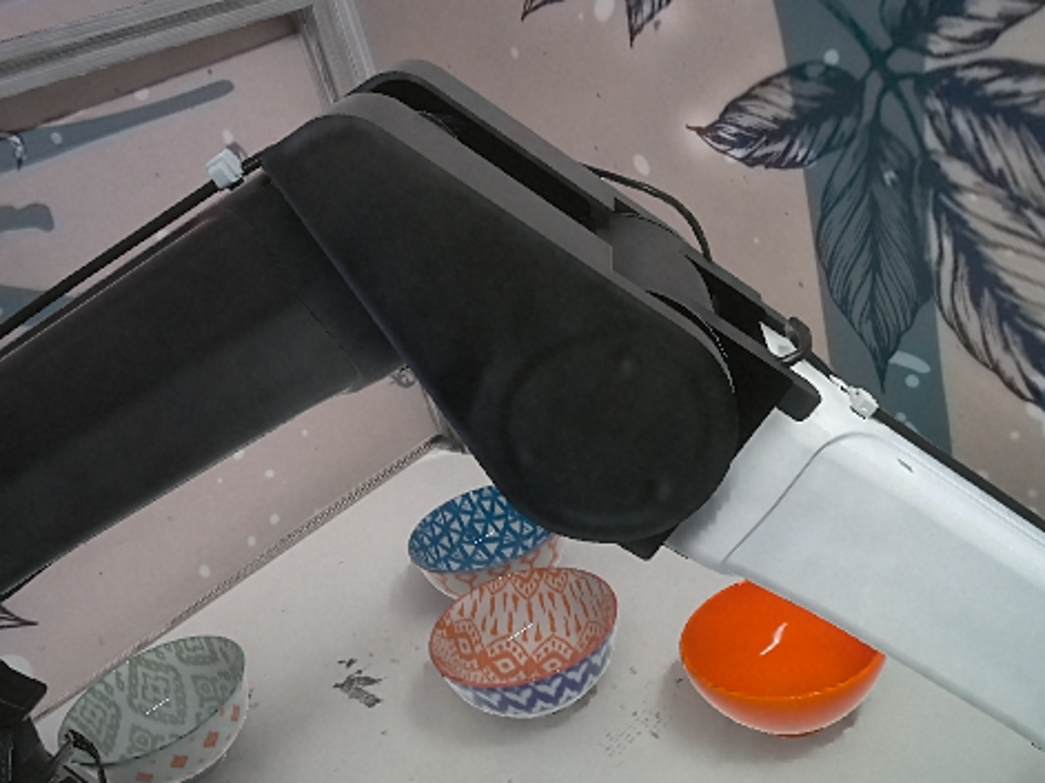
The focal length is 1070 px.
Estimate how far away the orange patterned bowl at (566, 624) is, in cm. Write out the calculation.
Physical size ≈ 11.4 cm
Edge pixels: (428, 643), (614, 643)
Size in pixels = 614 − 428 = 186 px
Depth = focal length × physical size / size in pixels = 1070 × 11.4 / 186 = 65.6 cm
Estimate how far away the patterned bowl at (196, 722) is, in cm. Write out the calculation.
Physical size ≈ 11.7 cm
Edge pixels: (69, 712), (246, 712)
Size in pixels = 246 − 69 = 177 px
Depth = focal length × physical size / size in pixels = 1070 × 11.7 / 177 = 70.7 cm
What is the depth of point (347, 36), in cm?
88.6
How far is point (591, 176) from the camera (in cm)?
30.6
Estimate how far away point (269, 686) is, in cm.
74.7
